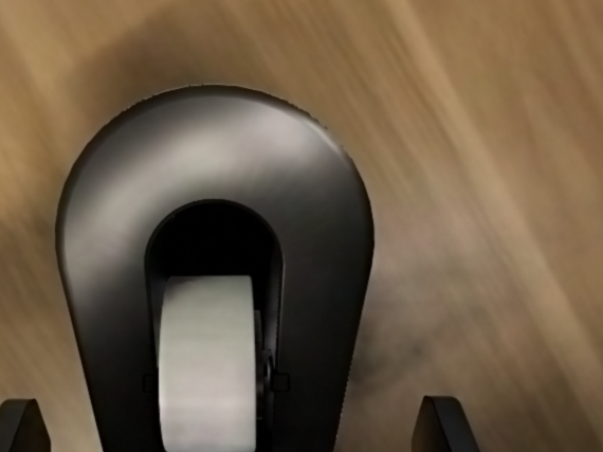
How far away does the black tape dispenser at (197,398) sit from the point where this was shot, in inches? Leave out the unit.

4.2

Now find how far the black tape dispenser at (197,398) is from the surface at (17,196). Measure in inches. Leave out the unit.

3.8

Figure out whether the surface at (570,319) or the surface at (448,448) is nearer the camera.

surface at (448,448)

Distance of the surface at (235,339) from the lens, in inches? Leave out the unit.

4.3

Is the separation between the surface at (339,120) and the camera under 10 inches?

yes

